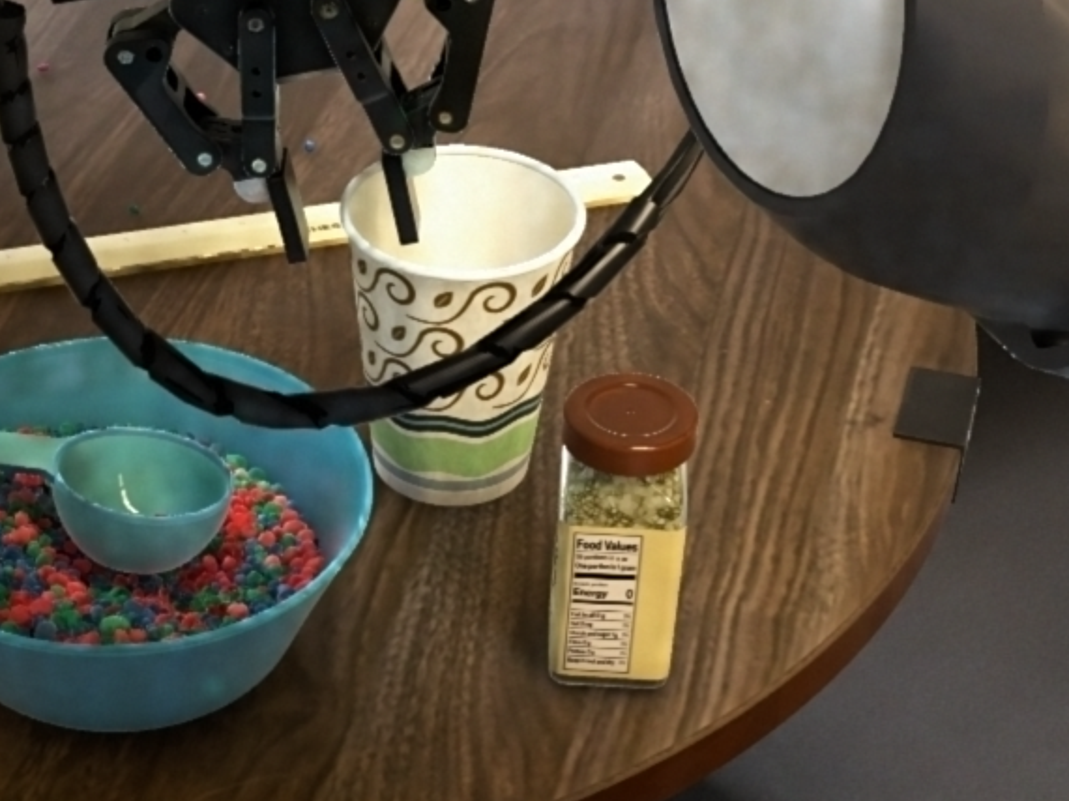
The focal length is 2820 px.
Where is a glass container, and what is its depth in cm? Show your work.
Pixel: (643, 536)
Edges: (552, 564), (681, 574)
Apparent size = √((681 − 552)² + (574 − 564)²) = 129 px
Physical size ≈ 4.3 cm
Depth = focal length × physical size ÷ apparent size = 2820 × 4.3 ÷ 129 = 94.0 cm
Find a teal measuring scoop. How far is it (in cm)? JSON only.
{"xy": [158, 523], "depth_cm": 93.9}
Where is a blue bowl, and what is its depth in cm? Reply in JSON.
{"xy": [249, 646], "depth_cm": 92.1}
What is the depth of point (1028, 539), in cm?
202.9
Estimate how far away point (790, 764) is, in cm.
185.9
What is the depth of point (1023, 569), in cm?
200.3
